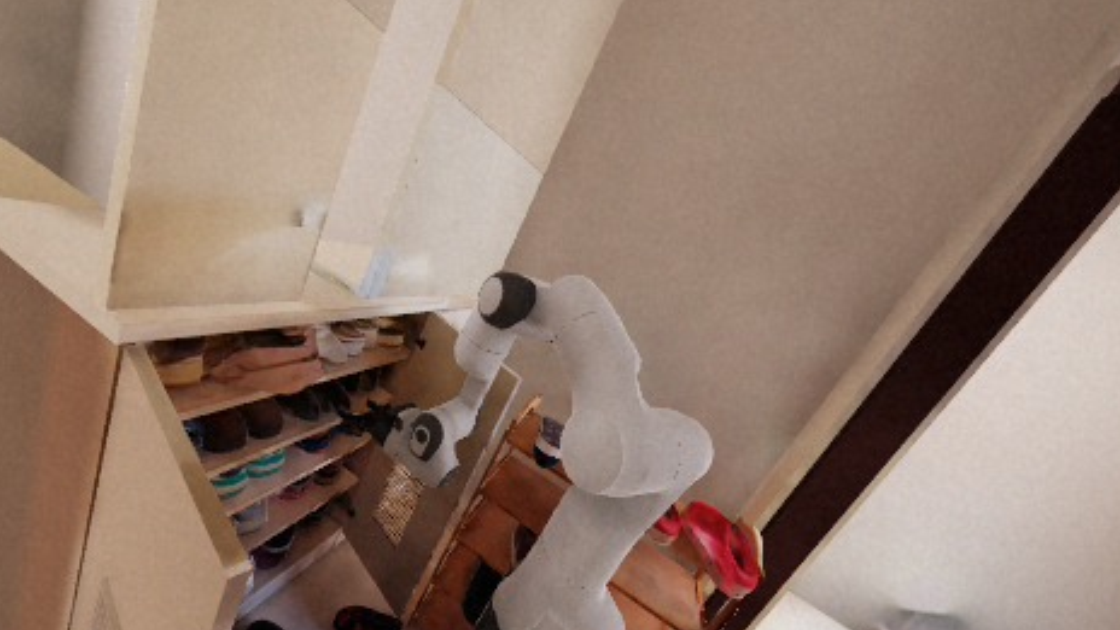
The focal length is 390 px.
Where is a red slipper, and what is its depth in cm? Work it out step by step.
Location: (713, 544)
Edge pixels: (702, 558), (743, 535)
Apparent span = √((743 - 702)² + (558 - 535)²) = 47 px
Real span ≈ 11.2 cm
Depth = focal length × real span / apparent span = 390 × 11.2 / 47 = 92.9 cm
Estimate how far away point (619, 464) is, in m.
0.422
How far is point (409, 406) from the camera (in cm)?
98.9
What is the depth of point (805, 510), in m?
1.123
